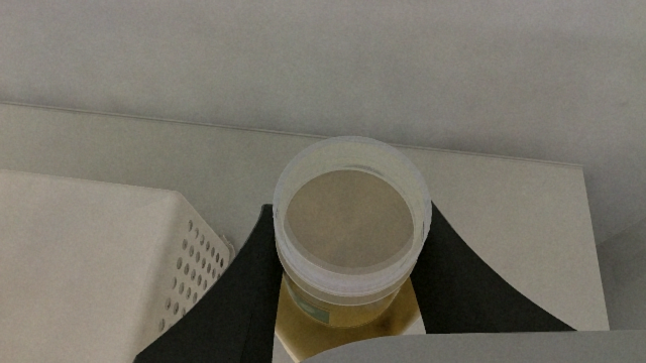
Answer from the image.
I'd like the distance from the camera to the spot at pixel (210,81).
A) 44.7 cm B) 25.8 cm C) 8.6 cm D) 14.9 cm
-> A
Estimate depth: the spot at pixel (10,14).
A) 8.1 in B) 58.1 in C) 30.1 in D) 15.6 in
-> D
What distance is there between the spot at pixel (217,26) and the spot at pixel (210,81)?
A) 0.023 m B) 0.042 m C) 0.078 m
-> C
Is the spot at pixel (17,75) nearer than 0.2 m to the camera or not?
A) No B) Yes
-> A
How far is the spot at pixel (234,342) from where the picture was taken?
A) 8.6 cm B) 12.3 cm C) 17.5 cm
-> A
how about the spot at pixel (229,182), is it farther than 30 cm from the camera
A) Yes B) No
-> A
